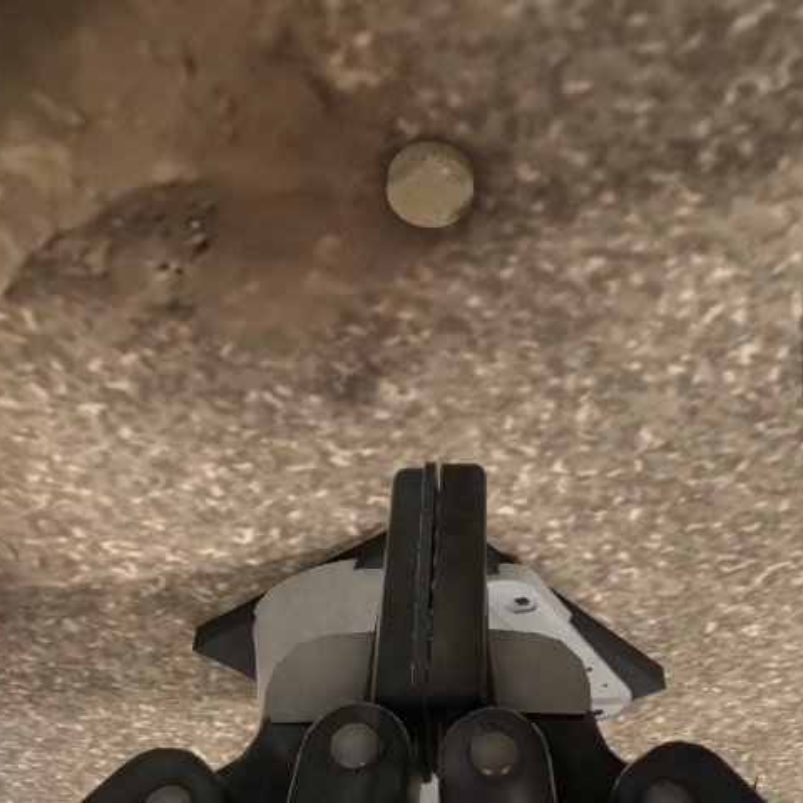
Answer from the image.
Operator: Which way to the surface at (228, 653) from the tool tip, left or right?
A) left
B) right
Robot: A
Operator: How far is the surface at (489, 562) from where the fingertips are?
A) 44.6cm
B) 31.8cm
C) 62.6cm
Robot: B
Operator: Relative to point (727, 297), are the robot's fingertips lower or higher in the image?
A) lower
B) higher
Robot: A
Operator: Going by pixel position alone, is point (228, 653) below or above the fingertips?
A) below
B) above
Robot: A
